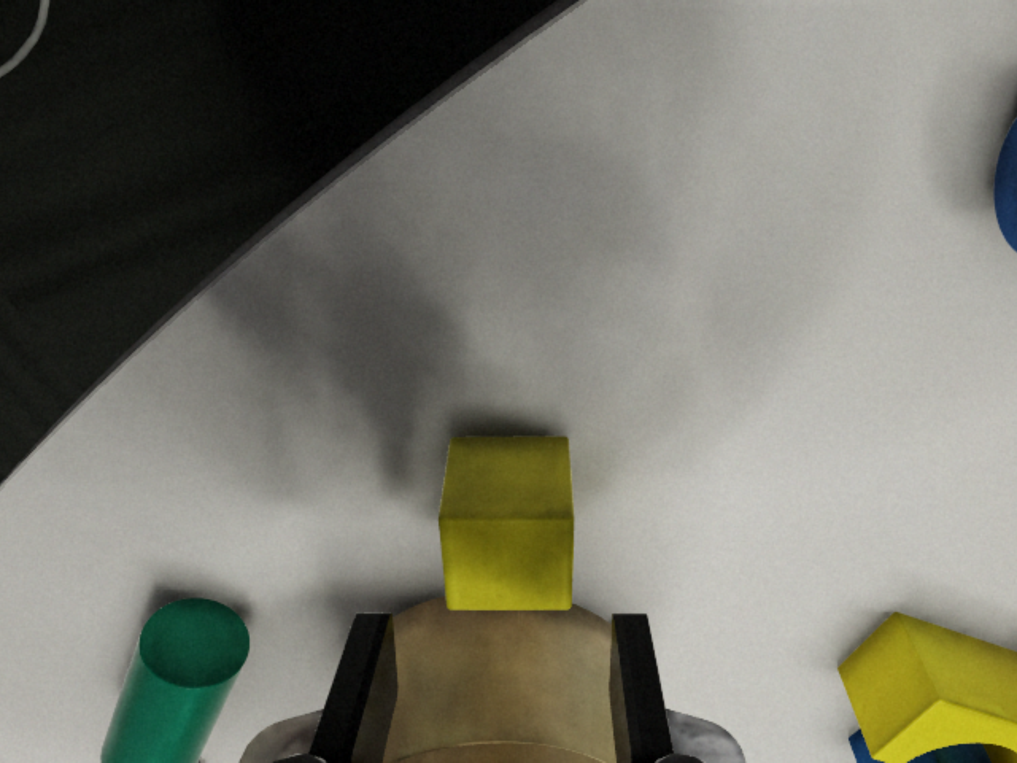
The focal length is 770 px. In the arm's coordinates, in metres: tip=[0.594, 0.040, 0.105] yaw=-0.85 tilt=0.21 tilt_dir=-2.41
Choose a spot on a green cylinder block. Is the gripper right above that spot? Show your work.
Green cylinder block: pixel (186, 689)
Going straight down, the gripper lands at: (506, 580)
Error right in the image ≈ -0.085 m
Error up in the image ≈ -0.044 m
Image right, in the arm's axes = (cos(yaw), sin(yaw)) = (cos(-0.85), sin(-0.85)) = (0.660, -0.751)
Image up, in the arm's axes = (-sin(yaw), cos(yaw)) = (0.751, 0.660)
Move = error right × image right + error up × image up = -0.085 × (0.660, -0.751) + (-0.044) × (0.751, 0.660) = (-0.089, 0.035) m
Target = tip + move = (0.594, 0.040) + (-0.089, 0.035) = (0.505, 0.075) m
Length of the move = √((-0.089)² + 0.035²) = 0.096 m
Lined up (within 0.02 m)? 0.096 ≥ 0.02, so no
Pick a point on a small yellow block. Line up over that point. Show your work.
Small yellow block: pixel (480, 539)
Going straight down, the gripper lands at: (506, 580)
Error right in the image ≈ -0.005 m
Error up in the image ≈ 0.012 m
Image right, in the arm's axes = (cos(yaw), sin(yaw)) = (cos(-0.85), sin(-0.85)) = (0.660, -0.751)
Image up, in the arm's axes = (-sin(yaw), cos(yaw)) = (0.751, 0.660)
Move = error right × image right + error up × image up = -0.005 × (0.660, -0.751) + 0.012 × (0.751, 0.660) = (0.006, 0.012) m
Target = tip + move = (0.594, 0.040) + (0.006, 0.012) = (0.600, 0.052) m
Length of the move = √(0.006² + 0.012²) = 0.013 m
Lined up before moving (within 0.02 m)? 0.013 < 0.02, so yes
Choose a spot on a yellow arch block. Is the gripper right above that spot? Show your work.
Yellow arch block: pixel (1016, 701)
Going straight down, the gripper lands at: (506, 580)
Error right in the image ≈ 0.142 m
Error up in the image ≈ -0.060 m
Image right, in the arm's axes = (cos(yaw), sin(yaw)) = (cos(-0.85), sin(-0.85)) = (0.660, -0.751)
Image up, in the arm's axes = (-sin(yaw), cos(yaw)) = (0.751, 0.660)
Move = error right × image right + error up × image up = 0.142 × (0.660, -0.751) + (-0.060) × (0.751, 0.660) = (0.049, -0.146) m
Target = tip + move = (0.594, 0.040) + (0.049, -0.146) = (0.643, -0.106) m
Length of the move = √(0.049² + (-0.146)²) = 0.154 m
Lined up (within 0.02 m)? 0.154 ≥ 0.02, so no
